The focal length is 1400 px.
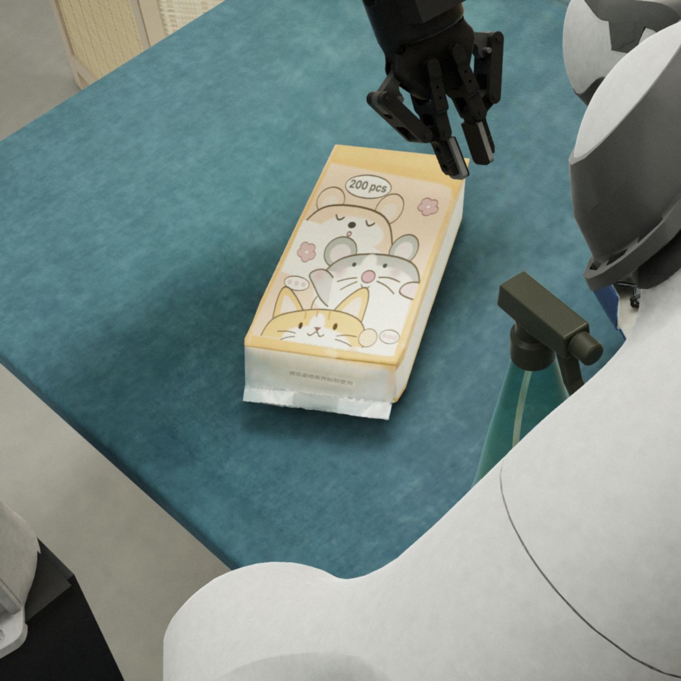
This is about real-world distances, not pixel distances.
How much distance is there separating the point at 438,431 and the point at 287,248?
21.4 centimetres

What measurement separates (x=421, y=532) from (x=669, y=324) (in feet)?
2.101

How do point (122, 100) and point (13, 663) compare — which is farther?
point (122, 100)

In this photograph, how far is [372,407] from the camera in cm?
115.8

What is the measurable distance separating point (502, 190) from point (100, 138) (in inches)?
17.25

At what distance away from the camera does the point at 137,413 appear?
48.49 inches

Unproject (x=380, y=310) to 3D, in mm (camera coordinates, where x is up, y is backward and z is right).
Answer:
(25, -1179, 33)

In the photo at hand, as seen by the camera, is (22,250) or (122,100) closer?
(22,250)

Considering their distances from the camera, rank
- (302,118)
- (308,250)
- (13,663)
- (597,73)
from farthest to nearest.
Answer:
1. (302,118)
2. (308,250)
3. (13,663)
4. (597,73)

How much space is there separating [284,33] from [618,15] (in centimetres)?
82.0

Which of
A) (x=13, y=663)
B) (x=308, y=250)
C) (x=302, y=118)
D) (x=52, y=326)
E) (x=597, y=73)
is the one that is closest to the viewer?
(x=597, y=73)

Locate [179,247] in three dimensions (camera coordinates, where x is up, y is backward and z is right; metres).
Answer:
(0.091, -1.368, -0.157)

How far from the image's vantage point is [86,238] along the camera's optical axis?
139.2 cm

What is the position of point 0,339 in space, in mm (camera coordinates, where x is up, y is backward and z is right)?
(1, -1312, -318)

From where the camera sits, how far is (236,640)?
613 mm

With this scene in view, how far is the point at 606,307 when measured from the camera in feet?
3.759

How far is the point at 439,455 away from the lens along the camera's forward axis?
116.3 centimetres

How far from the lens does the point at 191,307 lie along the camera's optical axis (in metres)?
1.311

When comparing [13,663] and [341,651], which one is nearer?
[341,651]

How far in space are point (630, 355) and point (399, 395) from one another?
2.291 feet

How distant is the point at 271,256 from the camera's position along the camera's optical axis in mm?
1344

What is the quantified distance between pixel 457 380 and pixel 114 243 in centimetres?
38.7

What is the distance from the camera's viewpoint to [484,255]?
1312 millimetres
